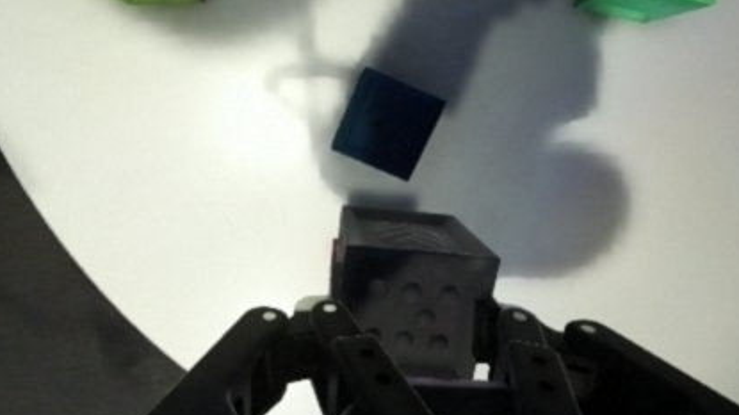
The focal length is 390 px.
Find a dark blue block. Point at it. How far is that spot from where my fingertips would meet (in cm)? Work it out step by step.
Where the fingertips would meet: at (398, 283), depth: about 17.2 cm
Dark blue block: at (397, 138), depth: about 24.6 cm
Ahead = object depth - fingertip depth = 24.6 - 17.2 = 7.4 cm
Right of the fingertips: about 1.2 cm
Down from the fingertips: about -7.8 cm
Distance = sqrt(ahead^2 + right^2 + down^2) = sqrt(7.4^2 + 1.2^2 + (-7.8)^2) = 10.8 cm
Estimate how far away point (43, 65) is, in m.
0.287
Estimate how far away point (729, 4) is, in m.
0.270
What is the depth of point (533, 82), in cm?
28.6
